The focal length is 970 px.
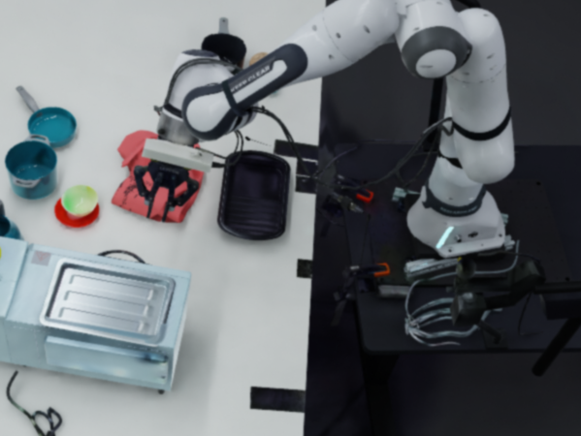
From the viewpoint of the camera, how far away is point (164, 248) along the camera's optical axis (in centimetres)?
213.0

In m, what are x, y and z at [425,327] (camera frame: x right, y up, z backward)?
(0.294, -0.241, -2.132)

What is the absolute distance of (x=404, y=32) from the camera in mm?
1677

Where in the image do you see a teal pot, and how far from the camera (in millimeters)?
(31,179), 2089 millimeters

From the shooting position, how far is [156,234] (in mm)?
2149

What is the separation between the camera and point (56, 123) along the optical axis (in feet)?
7.54

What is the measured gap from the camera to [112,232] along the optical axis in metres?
2.14

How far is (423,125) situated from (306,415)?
49.51 inches

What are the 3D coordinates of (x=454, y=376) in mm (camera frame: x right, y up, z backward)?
(495, -480, -2952)

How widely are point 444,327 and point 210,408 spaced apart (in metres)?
0.56

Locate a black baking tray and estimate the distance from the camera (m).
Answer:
(267, 202), 2.241 m

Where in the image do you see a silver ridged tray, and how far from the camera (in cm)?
(127, 290), 182.5 cm

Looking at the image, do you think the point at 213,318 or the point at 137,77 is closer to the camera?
the point at 213,318

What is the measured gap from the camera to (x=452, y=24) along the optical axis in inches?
65.61

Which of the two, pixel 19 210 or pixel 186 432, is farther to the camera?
pixel 19 210

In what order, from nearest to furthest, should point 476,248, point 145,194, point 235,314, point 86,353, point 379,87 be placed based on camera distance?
point 86,353 → point 145,194 → point 235,314 → point 476,248 → point 379,87

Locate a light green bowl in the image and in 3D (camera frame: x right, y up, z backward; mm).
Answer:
(75,204), at (-486, 30, -2158)

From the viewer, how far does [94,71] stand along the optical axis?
241.8 cm

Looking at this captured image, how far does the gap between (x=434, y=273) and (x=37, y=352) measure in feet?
2.96

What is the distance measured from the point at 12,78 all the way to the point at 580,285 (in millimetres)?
1421

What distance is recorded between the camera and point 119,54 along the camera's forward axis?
2.46 meters

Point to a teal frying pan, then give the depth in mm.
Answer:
[55,125], 2293 mm
